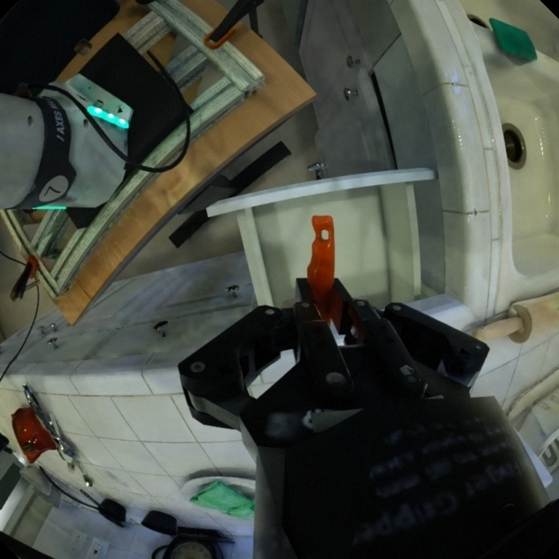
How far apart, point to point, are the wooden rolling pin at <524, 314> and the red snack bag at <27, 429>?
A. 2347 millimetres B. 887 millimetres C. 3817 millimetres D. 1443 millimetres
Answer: B. 887 millimetres
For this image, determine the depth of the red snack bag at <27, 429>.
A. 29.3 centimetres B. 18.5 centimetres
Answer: A. 29.3 centimetres
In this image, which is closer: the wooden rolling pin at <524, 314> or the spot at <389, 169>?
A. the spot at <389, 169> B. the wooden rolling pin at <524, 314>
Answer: B. the wooden rolling pin at <524, 314>
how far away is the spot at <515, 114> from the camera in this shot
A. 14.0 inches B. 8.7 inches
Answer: A. 14.0 inches
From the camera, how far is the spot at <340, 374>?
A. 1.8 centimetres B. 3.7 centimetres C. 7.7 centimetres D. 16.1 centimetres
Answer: C. 7.7 centimetres
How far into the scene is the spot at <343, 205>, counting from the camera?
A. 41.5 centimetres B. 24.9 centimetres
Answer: A. 41.5 centimetres
